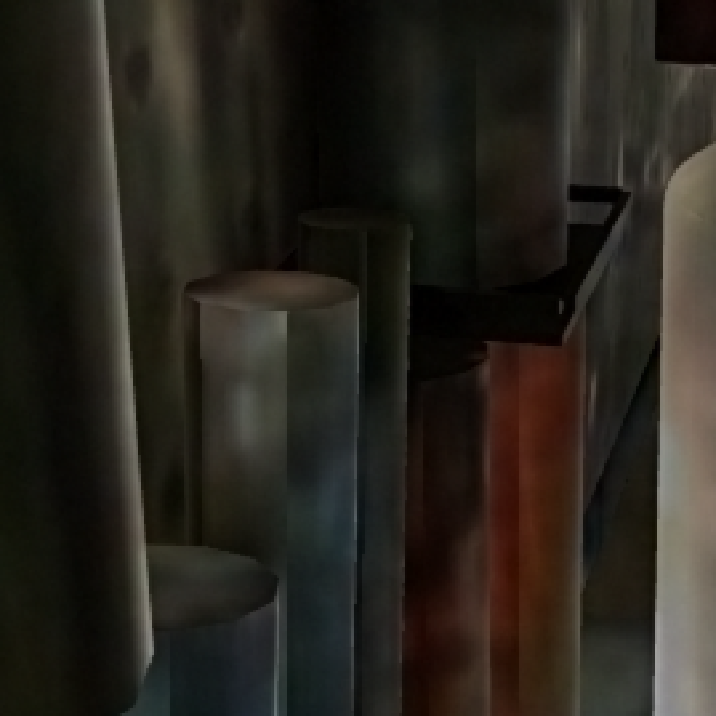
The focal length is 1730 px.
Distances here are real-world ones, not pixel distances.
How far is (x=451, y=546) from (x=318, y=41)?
0.068m

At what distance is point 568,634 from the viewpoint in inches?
10.57

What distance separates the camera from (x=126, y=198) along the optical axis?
0.184 meters

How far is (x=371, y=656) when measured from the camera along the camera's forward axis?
0.721 feet

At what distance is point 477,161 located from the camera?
21.5 centimetres

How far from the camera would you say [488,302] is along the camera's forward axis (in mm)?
215

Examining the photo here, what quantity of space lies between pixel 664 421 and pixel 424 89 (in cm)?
8.4

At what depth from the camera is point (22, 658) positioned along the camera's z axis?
101 mm

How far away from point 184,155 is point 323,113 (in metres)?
0.033

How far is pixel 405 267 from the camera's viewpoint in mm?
209

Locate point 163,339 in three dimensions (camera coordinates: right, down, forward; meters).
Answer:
(-0.022, -0.002, 0.196)

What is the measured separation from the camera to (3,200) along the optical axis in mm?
93

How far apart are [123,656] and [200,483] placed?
0.068 meters

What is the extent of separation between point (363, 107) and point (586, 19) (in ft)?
0.657

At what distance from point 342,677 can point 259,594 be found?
0.110ft

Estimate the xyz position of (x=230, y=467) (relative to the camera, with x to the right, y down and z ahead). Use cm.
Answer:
(-1.3, 1.1, 17.2)

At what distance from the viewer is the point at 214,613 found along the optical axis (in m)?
0.148

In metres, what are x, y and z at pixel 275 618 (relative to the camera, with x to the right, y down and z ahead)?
(-0.007, 0.023, 0.153)
